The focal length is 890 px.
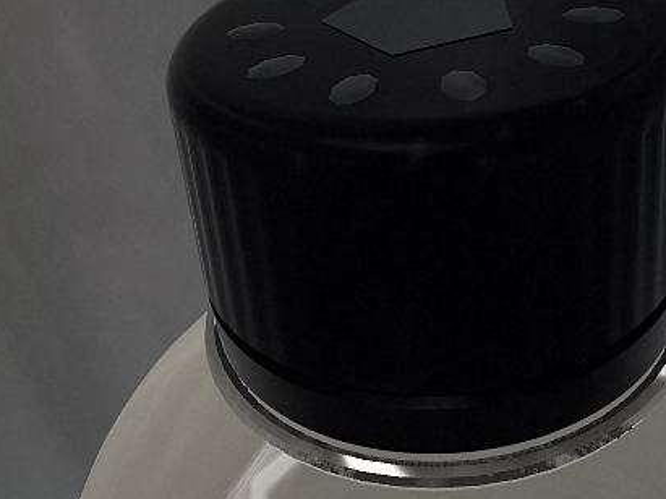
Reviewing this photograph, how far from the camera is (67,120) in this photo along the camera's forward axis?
0.211 m

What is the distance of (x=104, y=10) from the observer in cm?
19.2

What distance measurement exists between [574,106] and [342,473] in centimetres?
2.4

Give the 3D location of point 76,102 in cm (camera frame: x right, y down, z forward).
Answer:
(-5.8, -3.3, 20.7)

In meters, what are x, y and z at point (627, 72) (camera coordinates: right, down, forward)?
(0.014, -0.008, 0.041)

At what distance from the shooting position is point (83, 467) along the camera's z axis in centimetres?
27.6

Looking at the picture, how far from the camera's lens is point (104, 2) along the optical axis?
0.191 meters

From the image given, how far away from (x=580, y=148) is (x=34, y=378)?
0.232 meters

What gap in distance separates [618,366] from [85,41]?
6.78 inches

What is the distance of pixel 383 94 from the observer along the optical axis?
0.042m

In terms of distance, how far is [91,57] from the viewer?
200 millimetres

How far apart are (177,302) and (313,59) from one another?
0.202 meters

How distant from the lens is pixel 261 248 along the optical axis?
45 mm

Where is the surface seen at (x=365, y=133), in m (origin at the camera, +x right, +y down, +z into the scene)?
(0.001, -0.005, 0.040)

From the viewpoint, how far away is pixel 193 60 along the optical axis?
0.159ft

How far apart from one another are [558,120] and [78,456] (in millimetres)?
258

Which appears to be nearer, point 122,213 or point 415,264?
point 415,264

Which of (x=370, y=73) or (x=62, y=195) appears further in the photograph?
(x=62, y=195)

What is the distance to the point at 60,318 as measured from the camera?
0.248 meters

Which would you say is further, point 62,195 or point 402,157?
point 62,195
